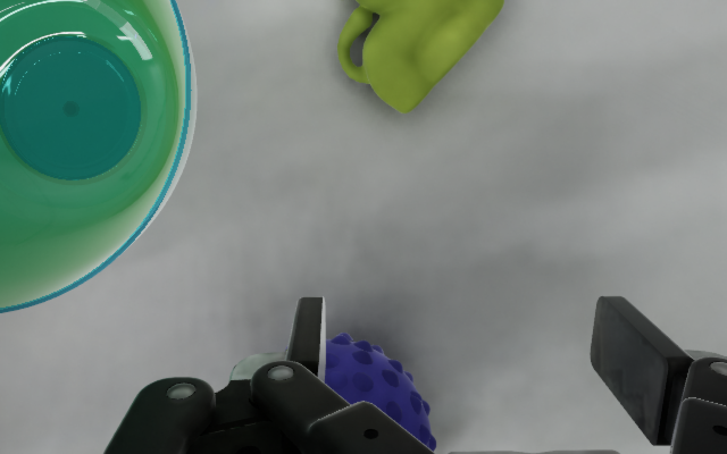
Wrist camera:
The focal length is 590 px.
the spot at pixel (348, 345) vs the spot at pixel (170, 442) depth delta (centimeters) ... 14
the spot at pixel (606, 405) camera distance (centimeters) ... 29
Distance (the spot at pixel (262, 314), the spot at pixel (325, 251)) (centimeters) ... 4
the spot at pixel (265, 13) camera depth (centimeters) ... 27
